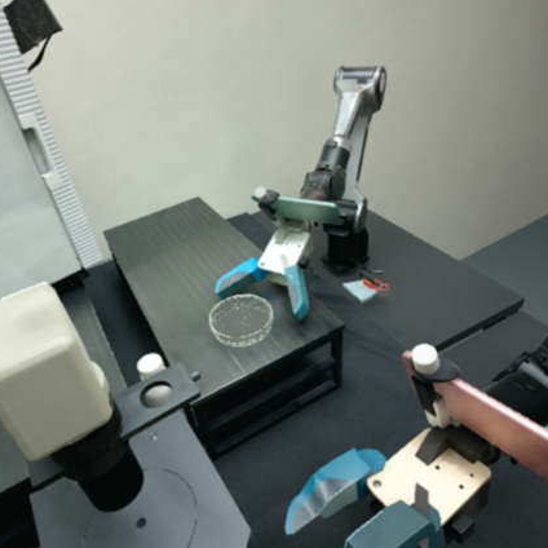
Query: How far off is the beige microscope at pixel (113, 526) from whoever took this picture?
Result: around 0.408 metres
Query: Is the low stand at pixel (144, 250) at less than 2 metres from the camera? Yes or no?
Result: yes
Query: Along the viewing direction, how far away is the point at (447, 516)?
Result: around 0.348 metres
Query: What's the z-distance of the dark grey block at pixel (36, 22) from the camera?
Result: around 0.574 metres
Query: Find how much deeper the point at (304, 39) is than the clear petri dish at pixel (256, 318) in this image.
Result: around 0.518 metres
Query: Compare the point at (498, 172) with the point at (253, 502): which one is closer to the camera?
Result: the point at (253, 502)
Query: What's the distance to the point at (507, 154) from the camera position?
Result: around 1.986 metres
